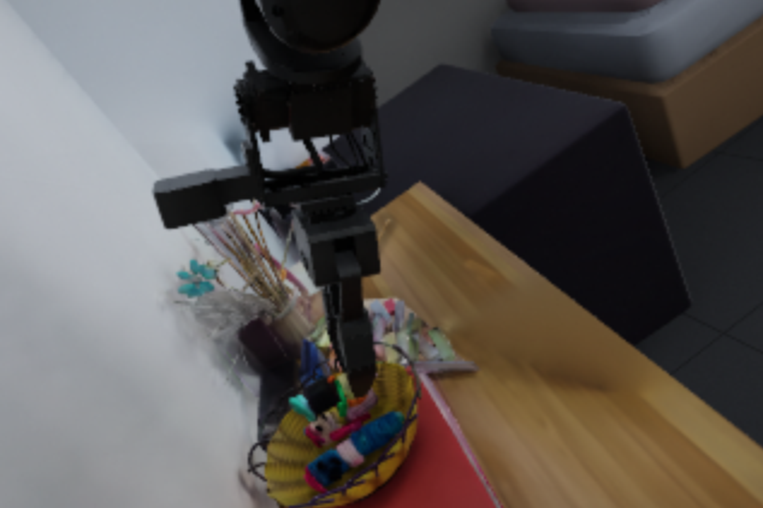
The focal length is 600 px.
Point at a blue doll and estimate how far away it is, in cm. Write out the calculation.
Pixel: (357, 446)
Endpoints: (306, 481), (392, 411)
Span in pixels = √((392 - 306)² + (481 - 411)²) = 111 px
Actual span ≈ 11.7 cm
Depth = focal length · actual span / span in pixels = 600 · 11.7 / 111 = 63.2 cm
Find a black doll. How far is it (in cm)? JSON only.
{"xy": [321, 391], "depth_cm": 55.9}
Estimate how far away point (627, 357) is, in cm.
59.3
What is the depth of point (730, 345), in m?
1.449
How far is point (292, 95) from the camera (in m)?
0.417
